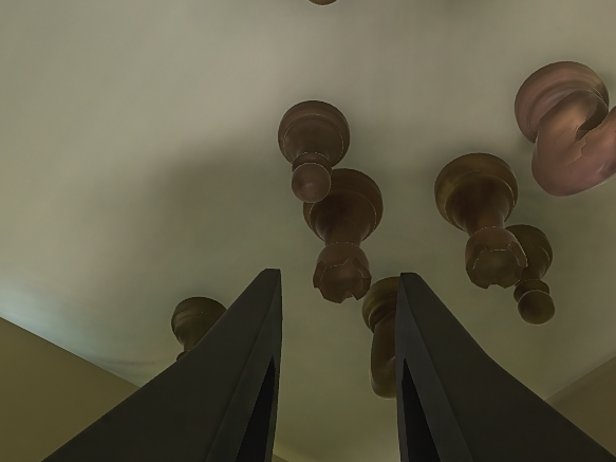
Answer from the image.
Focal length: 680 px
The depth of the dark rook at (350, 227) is 12.1 cm.
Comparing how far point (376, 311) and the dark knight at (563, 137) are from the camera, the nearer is the dark knight at (563, 137).
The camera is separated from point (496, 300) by 14.8 cm.
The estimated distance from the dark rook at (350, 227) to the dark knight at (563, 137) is 3.9 cm.
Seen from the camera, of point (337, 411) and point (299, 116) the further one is point (337, 411).
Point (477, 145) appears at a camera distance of 12.5 cm.
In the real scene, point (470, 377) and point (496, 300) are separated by 7.4 cm, point to point.
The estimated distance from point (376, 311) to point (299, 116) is 4.6 cm.
